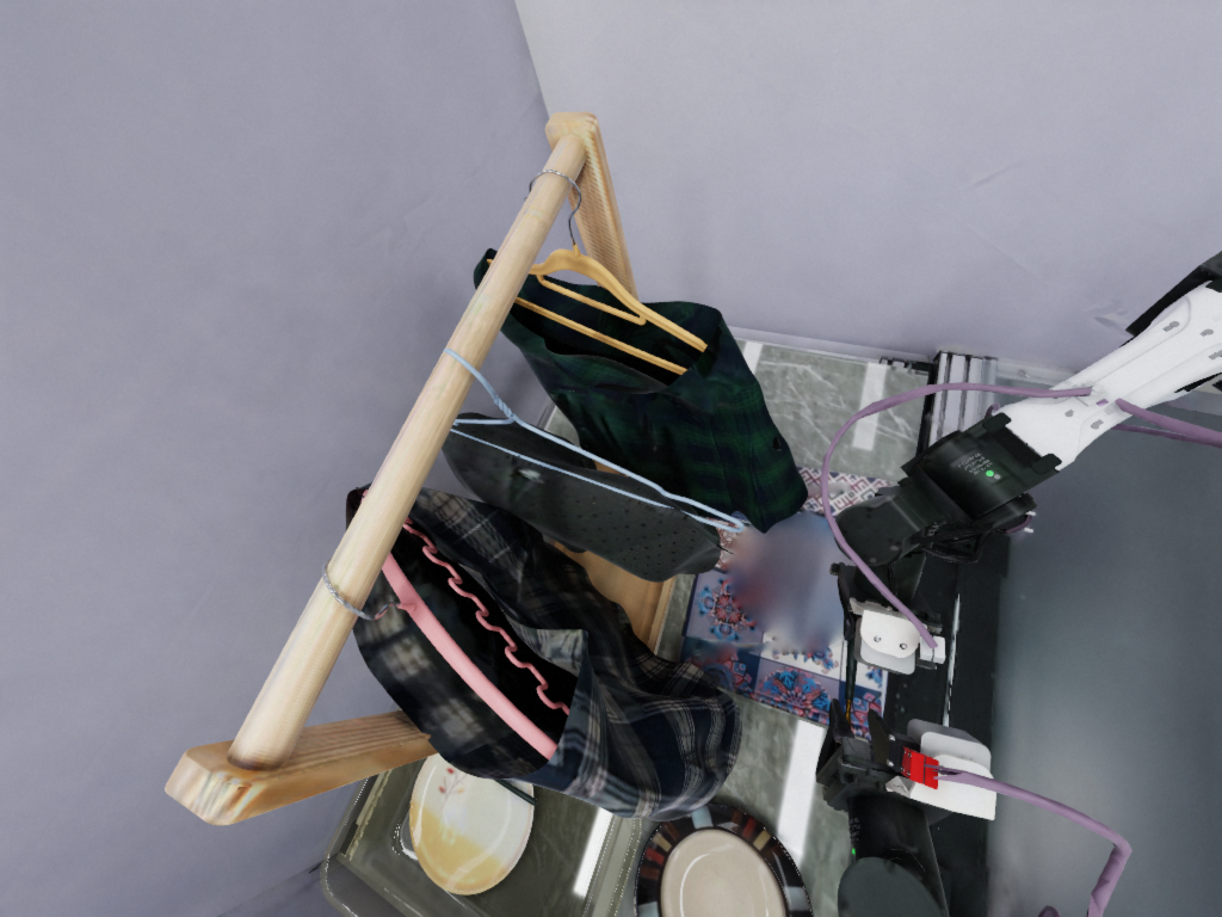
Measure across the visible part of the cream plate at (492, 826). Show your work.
True size ≈ 19.5 cm
Opposite edges: (410, 806), (519, 858)
Size in the image = √((519 - 410)² + (858 - 806)²) = 121 px
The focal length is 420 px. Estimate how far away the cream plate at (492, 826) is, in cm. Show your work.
Distance from the camera = focal length · true size / size in the image = 420 · 19.5 / 121 = 67.7 cm
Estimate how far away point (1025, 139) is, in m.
0.52
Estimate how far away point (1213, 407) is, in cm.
69.2
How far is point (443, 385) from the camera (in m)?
0.29
